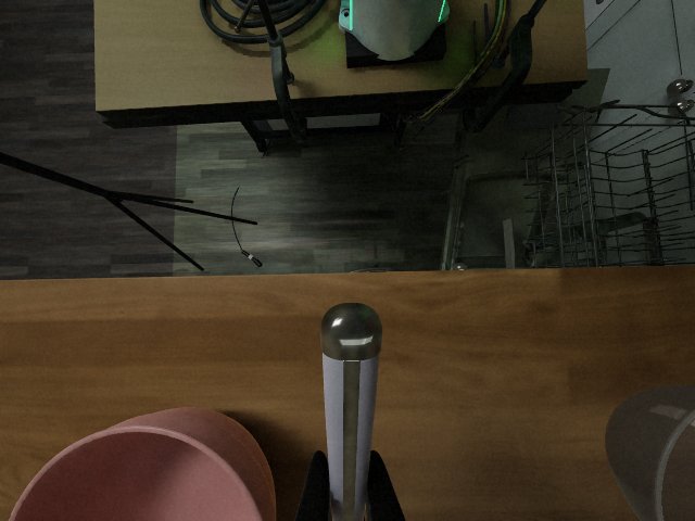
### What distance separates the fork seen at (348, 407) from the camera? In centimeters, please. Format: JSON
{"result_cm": 5.7}

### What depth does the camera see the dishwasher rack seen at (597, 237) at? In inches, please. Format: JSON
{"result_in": 20.8}

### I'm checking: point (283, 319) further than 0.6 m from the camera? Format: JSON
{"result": false}

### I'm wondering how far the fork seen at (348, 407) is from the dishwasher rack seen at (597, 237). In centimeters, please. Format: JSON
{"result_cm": 72.7}

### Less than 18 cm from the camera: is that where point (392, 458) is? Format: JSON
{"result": false}

